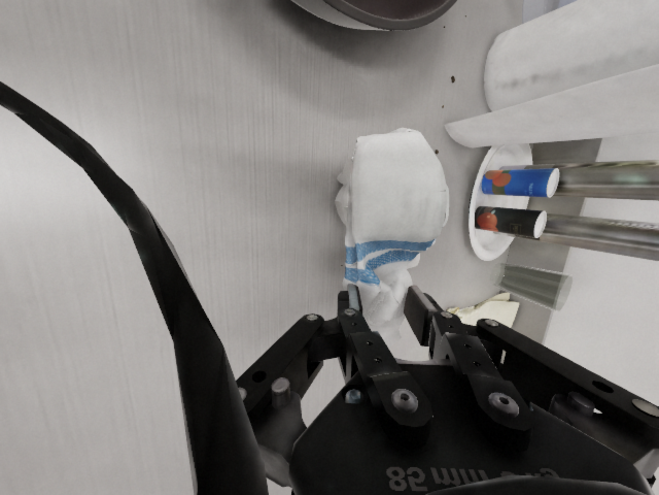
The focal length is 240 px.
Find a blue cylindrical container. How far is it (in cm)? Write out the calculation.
Location: (523, 177)
Opposite edges: (520, 169), (520, 195)
Span in the image = 195 - 169 = 26 px
Physical span ≈ 4.0 cm
Distance from the camera = focal length × physical span / span in the image = 240 × 4.0 / 26 = 36.9 cm
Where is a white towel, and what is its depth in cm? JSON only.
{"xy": [410, 186], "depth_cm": 12.9}
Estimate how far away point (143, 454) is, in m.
0.212
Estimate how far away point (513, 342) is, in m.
0.100
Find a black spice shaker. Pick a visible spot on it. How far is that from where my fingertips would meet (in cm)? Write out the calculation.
Where the fingertips would meet: pixel (380, 297), depth ≈ 16.7 cm
Black spice shaker: pixel (509, 223), depth ≈ 37.8 cm
Ahead = object depth - fingertip depth = 37.8 - 16.7 = 21.1 cm
Right of the fingertips ≈ 24.5 cm
Down from the fingertips ≈ -7.2 cm
Straight-line distance = √(ahead² + right² + down²) = √(21.1² + 24.5² + (-7.2)²) = 33.1 cm
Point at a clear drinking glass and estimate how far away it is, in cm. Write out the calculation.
Location: (546, 287)
Opposite edges: (525, 300), (533, 268)
Span in the image = √((533 - 525)² + (300 - 268)²) = 33 px
Physical span ≈ 6.4 cm
Distance from the camera = focal length × physical span / span in the image = 240 × 6.4 / 33 = 46.5 cm
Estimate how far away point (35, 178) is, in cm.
14.2
